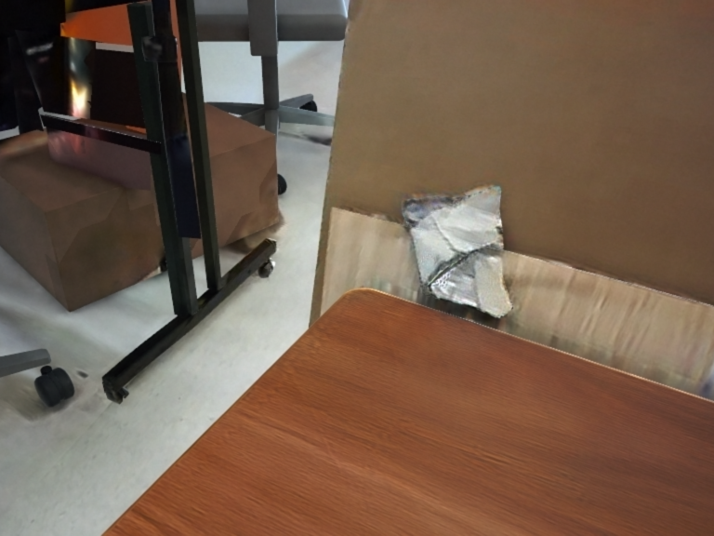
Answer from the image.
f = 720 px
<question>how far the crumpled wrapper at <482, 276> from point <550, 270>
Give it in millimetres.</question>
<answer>30 millimeters</answer>
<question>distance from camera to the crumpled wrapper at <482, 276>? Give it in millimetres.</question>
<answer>325 millimeters</answer>
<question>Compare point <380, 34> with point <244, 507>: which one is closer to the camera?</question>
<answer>Point <244, 507></answer>
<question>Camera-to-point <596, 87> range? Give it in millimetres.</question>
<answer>288 millimeters</answer>
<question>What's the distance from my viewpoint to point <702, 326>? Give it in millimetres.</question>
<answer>292 millimeters</answer>
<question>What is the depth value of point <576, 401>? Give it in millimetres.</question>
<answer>278 millimeters</answer>
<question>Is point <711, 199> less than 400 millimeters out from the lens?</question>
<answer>Yep</answer>
